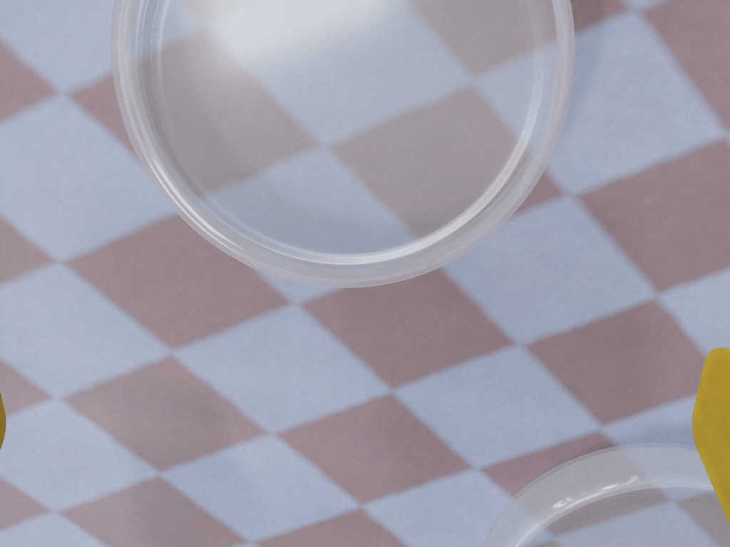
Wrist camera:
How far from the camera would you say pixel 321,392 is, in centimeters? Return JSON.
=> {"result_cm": 16.9}
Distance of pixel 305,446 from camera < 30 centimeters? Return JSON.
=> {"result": true}
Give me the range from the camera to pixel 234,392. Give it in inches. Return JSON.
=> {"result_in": 6.7}
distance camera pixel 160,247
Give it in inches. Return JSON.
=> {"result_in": 6.0}
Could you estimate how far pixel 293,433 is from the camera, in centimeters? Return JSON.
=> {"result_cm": 17.5}
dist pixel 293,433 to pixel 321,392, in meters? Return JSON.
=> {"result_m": 0.014}
